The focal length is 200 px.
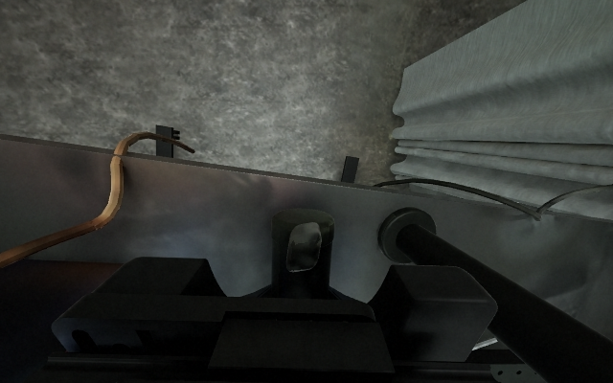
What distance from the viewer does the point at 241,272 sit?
0.554 feet

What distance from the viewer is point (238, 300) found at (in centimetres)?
3.9

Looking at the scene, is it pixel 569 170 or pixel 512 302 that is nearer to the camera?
pixel 512 302

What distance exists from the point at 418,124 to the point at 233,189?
105.4cm

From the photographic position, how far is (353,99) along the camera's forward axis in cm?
105.8

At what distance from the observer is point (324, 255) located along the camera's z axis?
11.6 centimetres

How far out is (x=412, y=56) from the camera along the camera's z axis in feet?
3.383

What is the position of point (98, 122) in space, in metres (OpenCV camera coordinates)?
(-1.017, -0.339, 0.970)

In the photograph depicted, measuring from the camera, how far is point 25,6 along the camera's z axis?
0.836 metres

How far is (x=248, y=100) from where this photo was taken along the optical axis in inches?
39.74

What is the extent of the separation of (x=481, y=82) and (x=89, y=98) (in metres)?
1.601

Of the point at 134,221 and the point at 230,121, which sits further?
the point at 230,121

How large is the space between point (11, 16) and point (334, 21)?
139.2 centimetres

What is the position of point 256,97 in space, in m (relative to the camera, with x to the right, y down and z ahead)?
(-0.255, -0.479, 1.010)

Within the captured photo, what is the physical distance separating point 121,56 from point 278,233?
132.1 centimetres

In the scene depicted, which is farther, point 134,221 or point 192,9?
point 192,9

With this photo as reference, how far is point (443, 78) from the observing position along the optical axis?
0.769 metres
